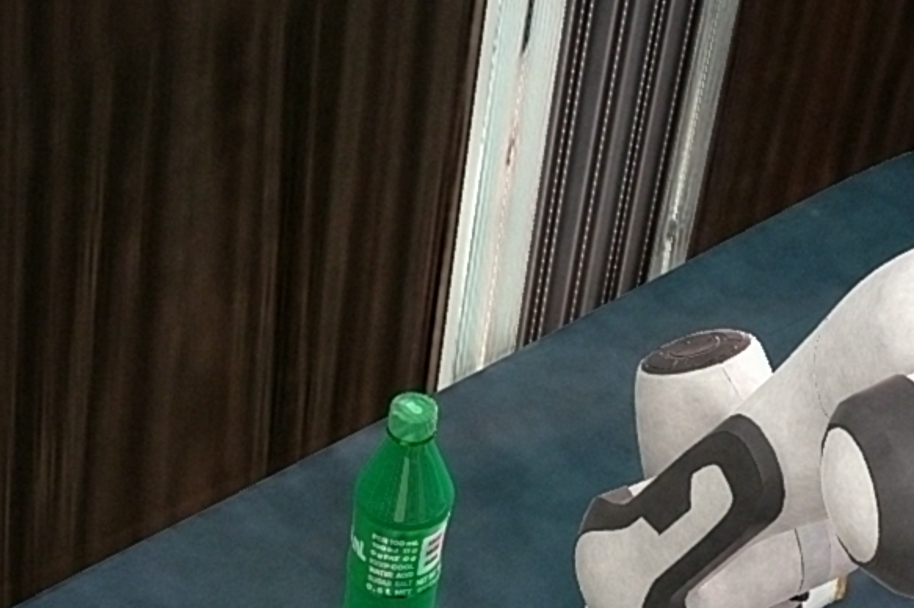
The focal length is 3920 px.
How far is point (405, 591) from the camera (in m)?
2.580
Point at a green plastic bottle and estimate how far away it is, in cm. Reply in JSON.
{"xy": [395, 491], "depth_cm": 253.2}
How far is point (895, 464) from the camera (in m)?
1.865
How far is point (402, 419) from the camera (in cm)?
250.5
